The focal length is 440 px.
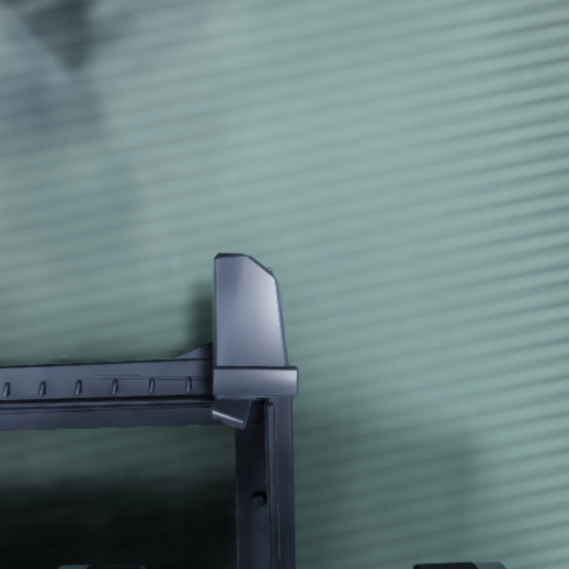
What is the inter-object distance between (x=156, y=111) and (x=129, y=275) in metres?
0.060

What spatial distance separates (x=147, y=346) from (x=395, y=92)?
0.128 m

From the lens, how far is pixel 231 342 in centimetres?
9.2

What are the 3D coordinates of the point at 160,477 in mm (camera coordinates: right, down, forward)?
(-45, 70, 158)

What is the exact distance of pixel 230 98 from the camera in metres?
0.156

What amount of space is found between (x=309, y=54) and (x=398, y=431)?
14.0cm

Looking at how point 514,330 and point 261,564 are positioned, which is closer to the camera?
point 261,564

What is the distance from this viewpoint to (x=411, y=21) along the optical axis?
0.525ft

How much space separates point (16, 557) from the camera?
0.510 feet

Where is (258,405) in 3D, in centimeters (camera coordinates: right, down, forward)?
(-0.7, 3.1, 11.3)

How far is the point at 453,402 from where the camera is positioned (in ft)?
0.539

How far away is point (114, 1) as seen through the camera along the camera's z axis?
0.499ft

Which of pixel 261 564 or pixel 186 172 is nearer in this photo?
pixel 261 564

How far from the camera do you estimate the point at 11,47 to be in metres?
0.150

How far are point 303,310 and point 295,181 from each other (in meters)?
0.047

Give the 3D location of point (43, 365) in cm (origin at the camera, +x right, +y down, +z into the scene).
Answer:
(-6.3, 2.1, 11.2)

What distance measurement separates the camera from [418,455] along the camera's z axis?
6.45 inches

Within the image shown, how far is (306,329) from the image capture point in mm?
160

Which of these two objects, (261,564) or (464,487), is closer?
(261,564)

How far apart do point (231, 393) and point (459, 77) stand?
0.141 m

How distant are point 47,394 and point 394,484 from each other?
0.401 feet
